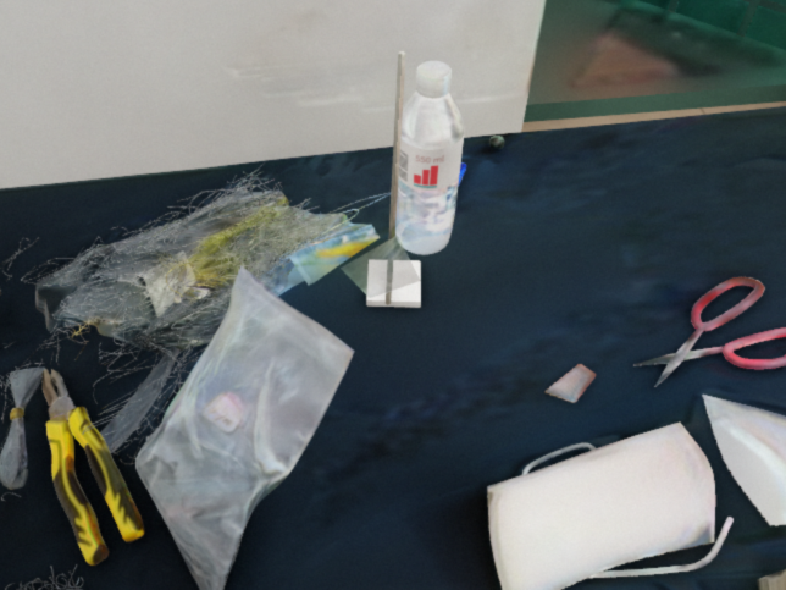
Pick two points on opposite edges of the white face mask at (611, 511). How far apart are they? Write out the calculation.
Real span ~ 18.6 cm
Endpoints: (489, 536), (715, 490)
Span in pixels = sqrt((715 - 489)**2 + (536 - 490)**2) = 231 px
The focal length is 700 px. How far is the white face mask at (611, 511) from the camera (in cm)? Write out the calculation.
Distance = focal length * real span / span in pixels = 700 * 18.6 / 231 = 56.4 cm
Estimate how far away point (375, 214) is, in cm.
82.4
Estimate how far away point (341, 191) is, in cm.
85.2
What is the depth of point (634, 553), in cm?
54.1
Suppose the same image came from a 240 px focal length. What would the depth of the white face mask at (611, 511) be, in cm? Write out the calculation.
Distance = focal length * real span / span in pixels = 240 * 18.6 / 231 = 19.3 cm
